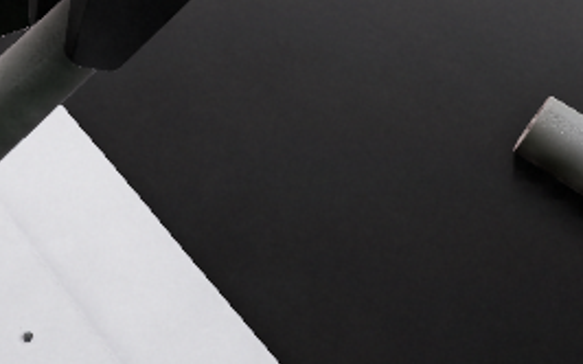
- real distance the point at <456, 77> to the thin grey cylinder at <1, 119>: 300 millimeters
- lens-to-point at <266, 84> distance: 348 millimeters
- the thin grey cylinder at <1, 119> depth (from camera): 134 millimeters
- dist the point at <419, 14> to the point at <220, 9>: 125 millimeters
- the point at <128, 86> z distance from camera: 325 millimeters
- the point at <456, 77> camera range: 389 millimeters
